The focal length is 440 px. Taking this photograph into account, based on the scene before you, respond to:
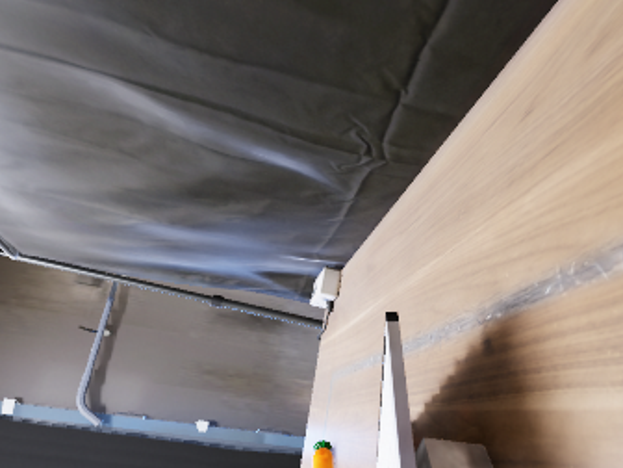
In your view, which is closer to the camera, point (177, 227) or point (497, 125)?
point (497, 125)

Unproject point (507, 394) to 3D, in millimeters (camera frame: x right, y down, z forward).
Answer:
(152, 124, 304)

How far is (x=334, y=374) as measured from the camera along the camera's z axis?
89.9cm

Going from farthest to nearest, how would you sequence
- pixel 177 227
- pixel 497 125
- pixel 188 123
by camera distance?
pixel 177 227, pixel 188 123, pixel 497 125

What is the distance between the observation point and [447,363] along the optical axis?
16.23 inches

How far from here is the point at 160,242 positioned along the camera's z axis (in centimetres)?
108.2

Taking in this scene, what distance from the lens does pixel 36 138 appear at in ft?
2.610

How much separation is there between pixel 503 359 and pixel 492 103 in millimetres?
281

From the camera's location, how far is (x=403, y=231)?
66.6 centimetres

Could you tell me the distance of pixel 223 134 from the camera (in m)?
0.673

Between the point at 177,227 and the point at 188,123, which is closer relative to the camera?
the point at 188,123

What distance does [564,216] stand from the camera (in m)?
0.296

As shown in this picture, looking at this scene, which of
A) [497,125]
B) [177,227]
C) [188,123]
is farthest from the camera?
[177,227]

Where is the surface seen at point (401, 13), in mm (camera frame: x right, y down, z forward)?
(93, -209, 448)

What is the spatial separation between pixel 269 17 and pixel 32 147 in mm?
535

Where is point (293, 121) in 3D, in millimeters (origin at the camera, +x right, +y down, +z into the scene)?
(-15, -142, 612)

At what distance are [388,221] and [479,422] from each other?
467mm

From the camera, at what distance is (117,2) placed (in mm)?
520

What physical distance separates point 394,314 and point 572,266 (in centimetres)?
13.7

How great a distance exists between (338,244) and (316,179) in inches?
9.36

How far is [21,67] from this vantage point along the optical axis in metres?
0.654

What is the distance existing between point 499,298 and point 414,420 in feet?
0.631
